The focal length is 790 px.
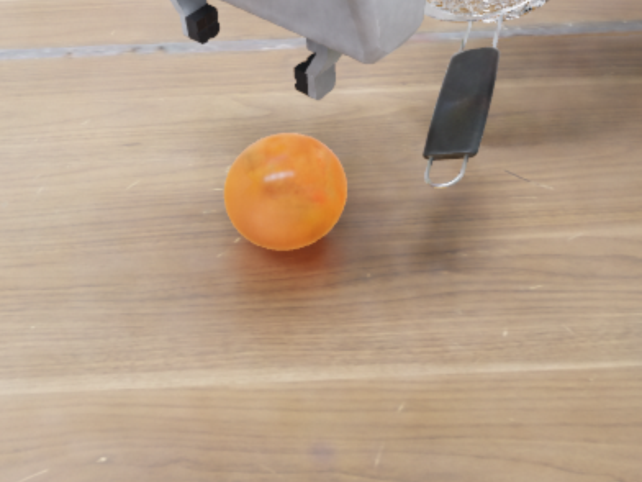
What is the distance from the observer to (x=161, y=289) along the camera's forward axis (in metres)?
0.515

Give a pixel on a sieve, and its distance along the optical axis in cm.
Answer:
(465,72), 47.4 cm

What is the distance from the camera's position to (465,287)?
1.745 feet

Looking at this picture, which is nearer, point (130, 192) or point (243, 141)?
point (130, 192)

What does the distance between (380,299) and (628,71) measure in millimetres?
352

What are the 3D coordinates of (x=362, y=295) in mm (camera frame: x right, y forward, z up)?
(27, 522, -36)

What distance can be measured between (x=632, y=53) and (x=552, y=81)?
0.094 m

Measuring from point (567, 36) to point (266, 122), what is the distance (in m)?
0.307

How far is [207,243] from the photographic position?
0.545 meters

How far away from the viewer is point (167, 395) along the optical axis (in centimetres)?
46.2

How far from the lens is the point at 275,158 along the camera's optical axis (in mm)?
497

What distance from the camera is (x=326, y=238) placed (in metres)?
0.555

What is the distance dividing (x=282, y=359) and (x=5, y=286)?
0.191 meters

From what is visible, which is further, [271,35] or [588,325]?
[271,35]

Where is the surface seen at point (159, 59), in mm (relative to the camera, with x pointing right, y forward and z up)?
(-145, 692, 162)

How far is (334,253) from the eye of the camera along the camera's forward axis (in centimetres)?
54.6

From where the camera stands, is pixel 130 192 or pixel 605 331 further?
pixel 130 192

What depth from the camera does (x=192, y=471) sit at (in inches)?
17.01
